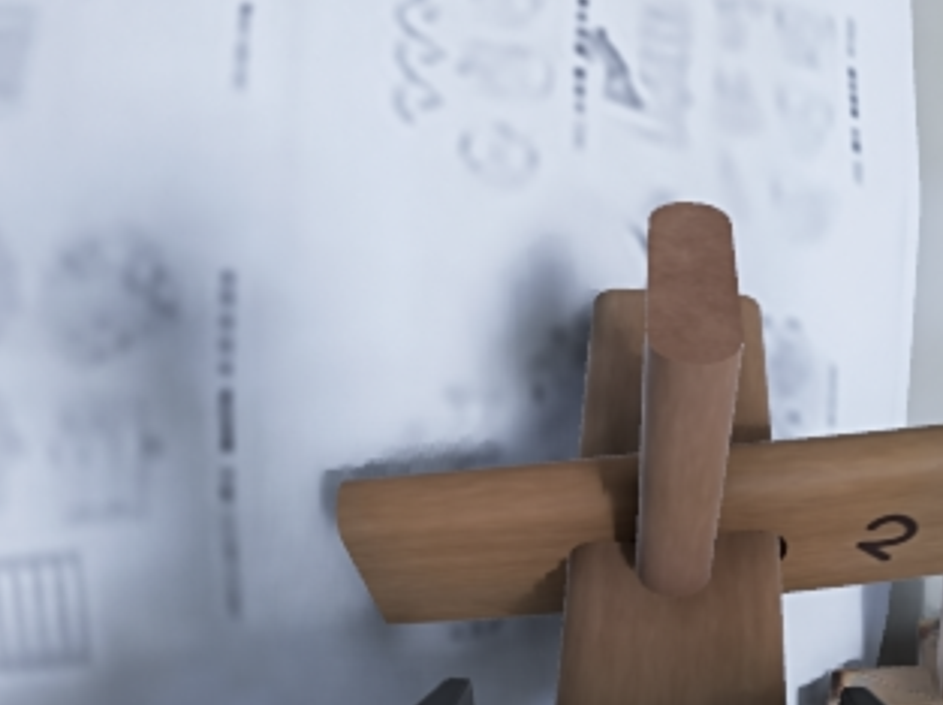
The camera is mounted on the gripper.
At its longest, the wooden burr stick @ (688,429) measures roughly 0.048 m.
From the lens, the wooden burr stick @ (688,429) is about 0.093 m away.
